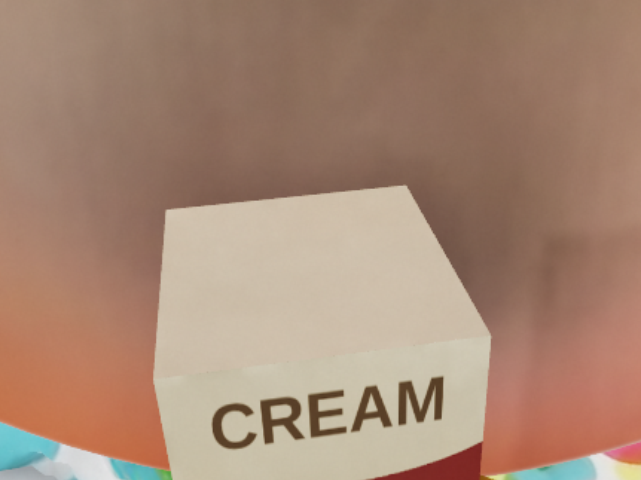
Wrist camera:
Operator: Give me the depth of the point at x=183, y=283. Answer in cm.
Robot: 7.0 cm
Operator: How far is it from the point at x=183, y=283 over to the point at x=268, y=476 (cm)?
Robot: 1.9 cm
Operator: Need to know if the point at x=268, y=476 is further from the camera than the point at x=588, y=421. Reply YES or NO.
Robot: NO
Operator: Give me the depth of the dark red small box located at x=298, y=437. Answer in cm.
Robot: 6.4 cm
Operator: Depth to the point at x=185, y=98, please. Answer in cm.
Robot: 12.4 cm
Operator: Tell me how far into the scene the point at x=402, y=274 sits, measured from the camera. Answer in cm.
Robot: 7.0 cm
